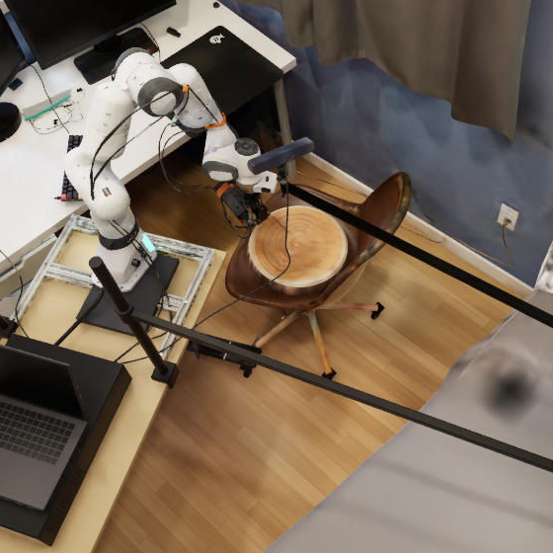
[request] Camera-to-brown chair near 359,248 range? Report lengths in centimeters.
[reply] 253 centimeters.
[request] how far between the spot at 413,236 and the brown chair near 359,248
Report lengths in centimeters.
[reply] 64 centimeters.
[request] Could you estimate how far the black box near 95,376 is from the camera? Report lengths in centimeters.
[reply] 196 centimeters.
